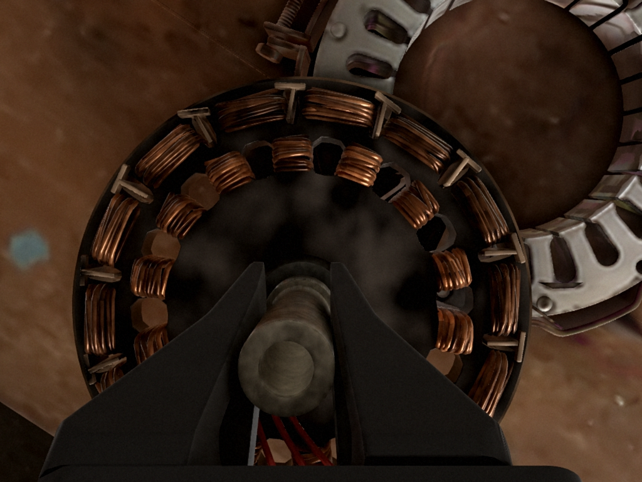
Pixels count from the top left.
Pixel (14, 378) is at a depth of 24.5 cm.
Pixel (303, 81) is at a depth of 19.3 cm.
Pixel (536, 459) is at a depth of 24.5 cm.
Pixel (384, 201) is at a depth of 19.4 cm.
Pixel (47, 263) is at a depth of 24.3 cm.
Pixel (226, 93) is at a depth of 19.3 cm.
